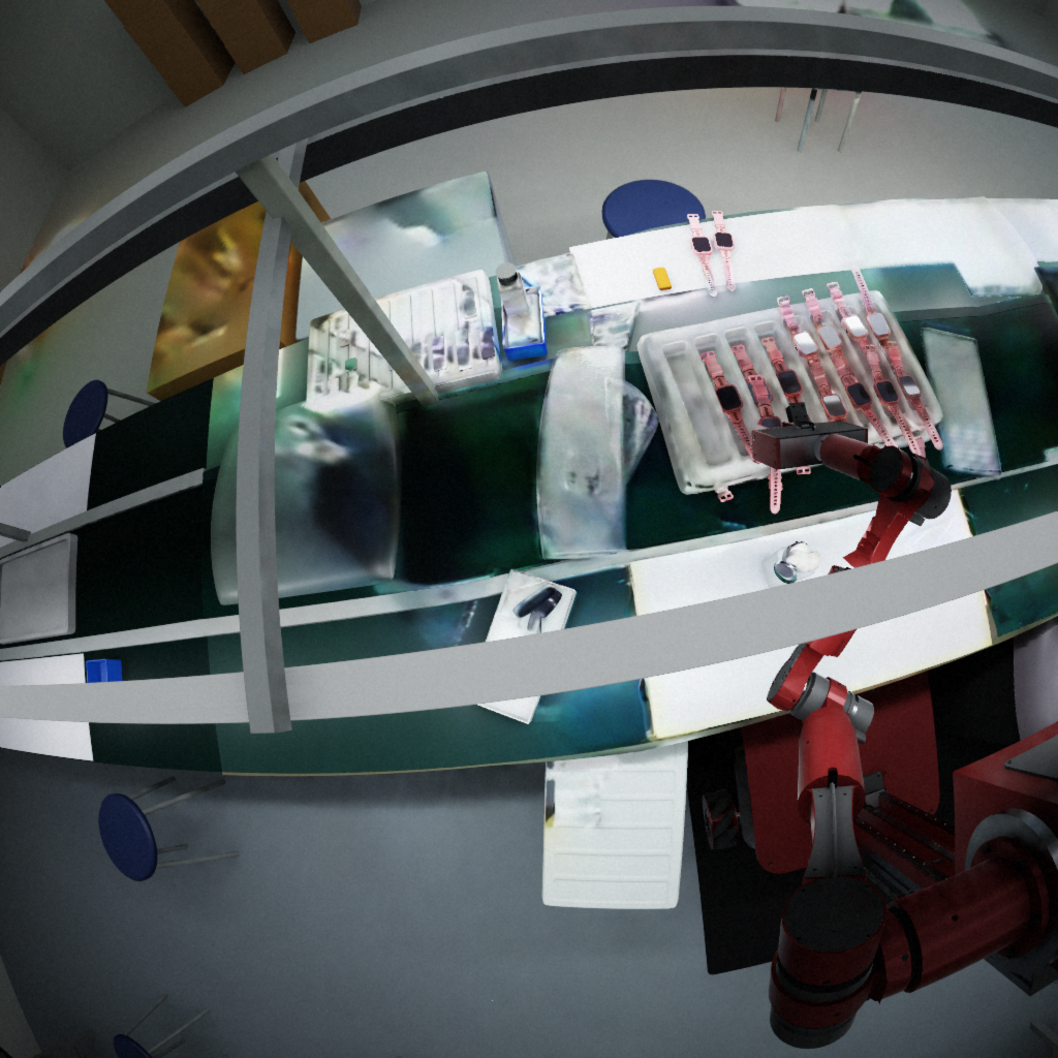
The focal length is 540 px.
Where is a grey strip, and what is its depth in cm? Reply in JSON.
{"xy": [461, 592], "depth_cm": 92.6}
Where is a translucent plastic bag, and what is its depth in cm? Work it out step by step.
Pixel: (591, 521)
Edges: (537, 448), (642, 458)
Apparent size = √((642 − 537)² + (458 − 448)²) = 105 px
True size ≈ 18.8 cm
Depth = focal length × true size / apparent size = 540 × 18.8 / 105 = 96.7 cm
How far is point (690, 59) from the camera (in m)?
0.542
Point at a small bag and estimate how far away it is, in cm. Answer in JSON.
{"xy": [613, 318], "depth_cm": 99.9}
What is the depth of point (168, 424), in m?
1.169
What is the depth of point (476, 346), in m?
1.015
